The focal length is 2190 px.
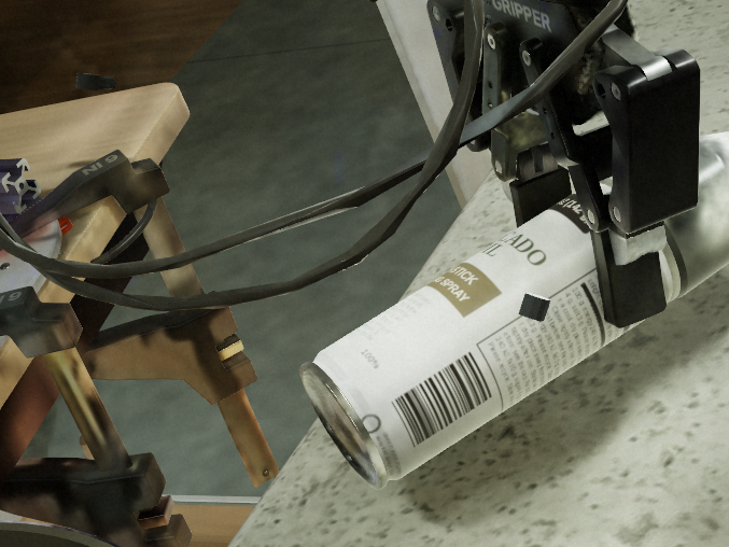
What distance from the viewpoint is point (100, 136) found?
4.397 ft

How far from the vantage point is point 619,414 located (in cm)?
78.7

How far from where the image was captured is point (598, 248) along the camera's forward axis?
74.5 cm

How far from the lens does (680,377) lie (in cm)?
79.2

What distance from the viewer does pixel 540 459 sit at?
0.78m

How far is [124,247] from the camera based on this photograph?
4.075 feet

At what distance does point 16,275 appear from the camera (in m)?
1.20

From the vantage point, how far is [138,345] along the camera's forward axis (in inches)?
51.06

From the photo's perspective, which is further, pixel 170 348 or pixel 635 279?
pixel 170 348

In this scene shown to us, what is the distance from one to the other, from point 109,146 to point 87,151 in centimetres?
1.5

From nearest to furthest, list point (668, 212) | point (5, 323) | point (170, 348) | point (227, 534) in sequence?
point (668, 212) < point (5, 323) < point (170, 348) < point (227, 534)

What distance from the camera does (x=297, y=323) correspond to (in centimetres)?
269.6

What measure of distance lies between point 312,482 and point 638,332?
0.14m

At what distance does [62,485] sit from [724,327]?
1.556 ft

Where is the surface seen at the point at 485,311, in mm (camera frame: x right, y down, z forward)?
(41, 13, 746)

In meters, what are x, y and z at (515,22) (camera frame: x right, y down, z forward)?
(0.051, -0.085, 0.742)

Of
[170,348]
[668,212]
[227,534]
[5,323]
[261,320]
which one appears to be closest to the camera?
[668,212]

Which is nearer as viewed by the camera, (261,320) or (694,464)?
(694,464)

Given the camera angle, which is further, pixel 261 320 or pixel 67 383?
pixel 261 320

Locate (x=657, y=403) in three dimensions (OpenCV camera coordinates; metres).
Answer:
(0.105, 0.046, 0.784)

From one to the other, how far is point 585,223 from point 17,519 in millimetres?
1883

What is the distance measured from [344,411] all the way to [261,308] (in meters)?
2.03

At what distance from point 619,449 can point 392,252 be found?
6.524 feet
